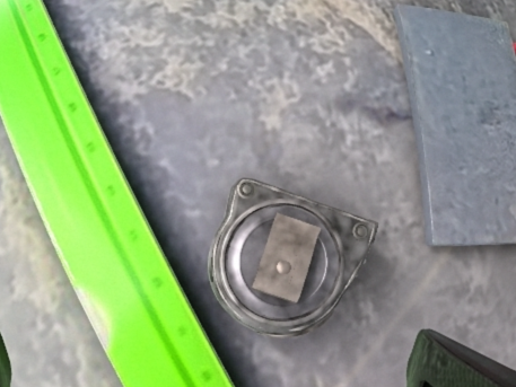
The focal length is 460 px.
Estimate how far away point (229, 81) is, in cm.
25.5
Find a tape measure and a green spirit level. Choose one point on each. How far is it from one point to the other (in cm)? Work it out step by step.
Tape measure: at (270, 264), depth ≈ 19.5 cm
Green spirit level: at (26, 54), depth ≈ 23.8 cm
Difference in the image plane ≈ 17.1 cm
Depth difference = 23.8 - 19.5 = 4.3 cm
Distance = sqrt(difference in the image plane^2 + depth difference^2) = sqrt(17.1^2 + 4.3^2) = 17.6 cm
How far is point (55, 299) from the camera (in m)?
0.23
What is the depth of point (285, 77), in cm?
25.6
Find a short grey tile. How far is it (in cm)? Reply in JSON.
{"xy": [490, 196], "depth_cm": 23.5}
